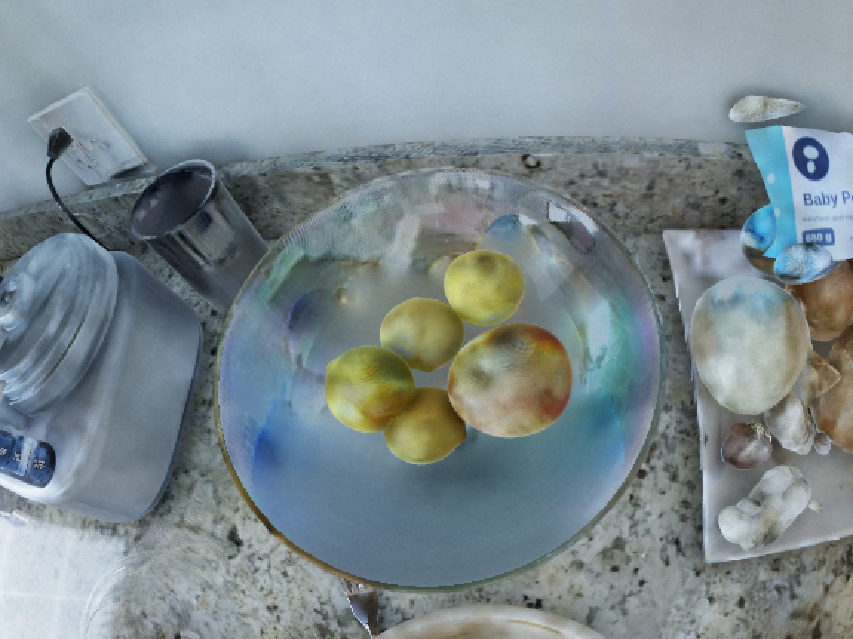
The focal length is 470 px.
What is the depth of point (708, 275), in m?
0.340
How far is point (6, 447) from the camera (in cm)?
29.5
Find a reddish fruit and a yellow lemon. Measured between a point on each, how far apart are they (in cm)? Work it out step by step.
Reddish fruit: at (528, 386), depth ≈ 26.4 cm
Yellow lemon: at (502, 286), depth ≈ 30.9 cm
Difference in the image plane ≈ 6.0 cm
Depth difference = 30.9 − 26.4 = 4.5 cm
Total distance = √(difference in the image plane² + depth difference²) = √(6.0² + 4.5²) = 7.5 cm
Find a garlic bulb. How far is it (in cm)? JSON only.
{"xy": [742, 519], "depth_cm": 20.6}
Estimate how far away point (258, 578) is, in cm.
32.2
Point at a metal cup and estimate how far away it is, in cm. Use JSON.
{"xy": [180, 212], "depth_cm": 43.1}
